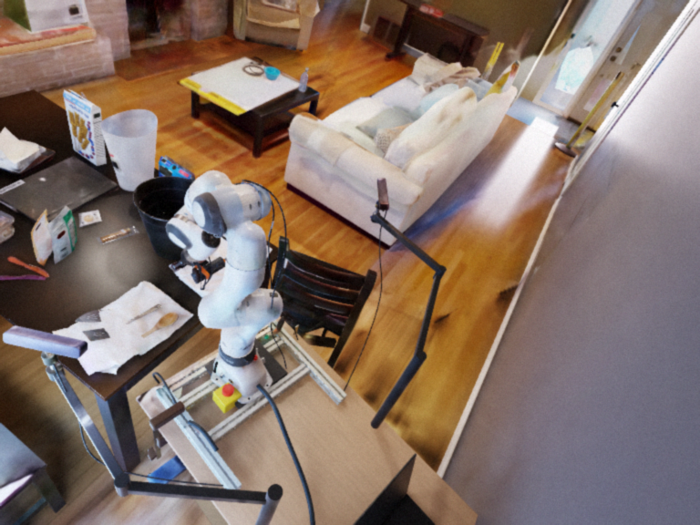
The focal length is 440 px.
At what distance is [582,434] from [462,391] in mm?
1625

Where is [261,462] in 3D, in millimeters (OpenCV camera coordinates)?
(-285, 642, 1416)

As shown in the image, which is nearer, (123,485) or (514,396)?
(123,485)

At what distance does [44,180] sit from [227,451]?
1.485 m

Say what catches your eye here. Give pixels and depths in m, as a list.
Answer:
- white translucent bin [128, 153]: 1.919 m
- food carton [83, 134]: 2.079 m
- green snack pouch [60, 231]: 1.651 m
- napkin tray [44, 156]: 2.107 m
- white towel [128, 340]: 1.544 m

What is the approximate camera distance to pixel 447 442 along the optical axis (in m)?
2.445

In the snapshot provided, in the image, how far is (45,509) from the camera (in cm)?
179.4

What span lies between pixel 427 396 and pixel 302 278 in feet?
4.050

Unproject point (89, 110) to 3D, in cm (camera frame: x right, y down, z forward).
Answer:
(-115.6, -67.4, 195.9)

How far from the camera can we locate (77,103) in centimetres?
197.9

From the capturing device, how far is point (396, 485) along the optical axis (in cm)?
130.0

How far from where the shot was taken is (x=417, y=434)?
243.4 cm

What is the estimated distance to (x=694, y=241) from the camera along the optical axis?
3.833 feet

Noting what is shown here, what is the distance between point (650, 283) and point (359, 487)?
1085 millimetres

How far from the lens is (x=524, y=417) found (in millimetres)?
1609

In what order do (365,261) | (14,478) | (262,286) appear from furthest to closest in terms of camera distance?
(365,261)
(262,286)
(14,478)

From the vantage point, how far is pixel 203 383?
5.085ft

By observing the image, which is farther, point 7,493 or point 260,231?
point 7,493
